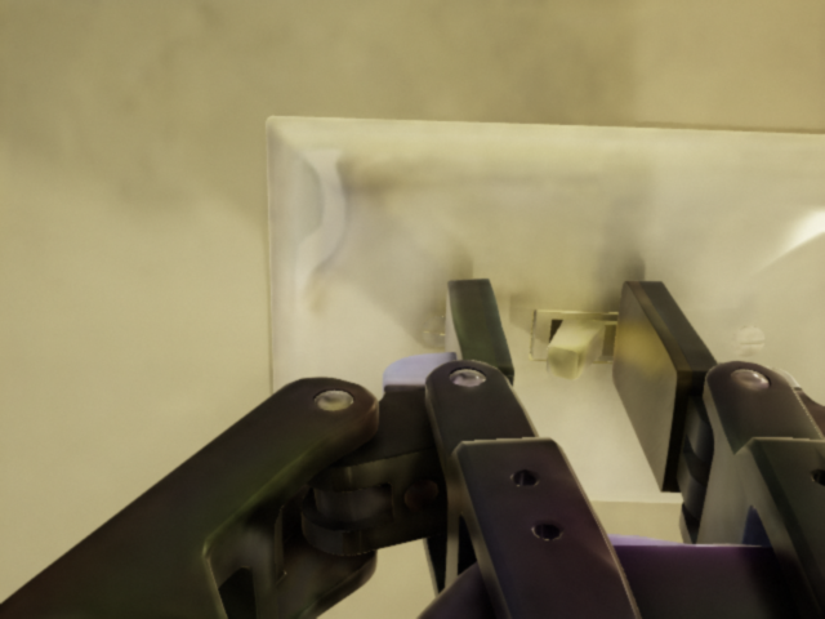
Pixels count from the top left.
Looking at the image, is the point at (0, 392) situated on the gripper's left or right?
Left
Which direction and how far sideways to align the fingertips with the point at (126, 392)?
Left 8.5 centimetres
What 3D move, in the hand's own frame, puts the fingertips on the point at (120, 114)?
Left 7.9 centimetres / up 3.8 centimetres / forward 1.2 centimetres
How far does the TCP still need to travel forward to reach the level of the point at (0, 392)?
1.2 centimetres
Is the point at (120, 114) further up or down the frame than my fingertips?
Up
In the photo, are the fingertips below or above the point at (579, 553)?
Above
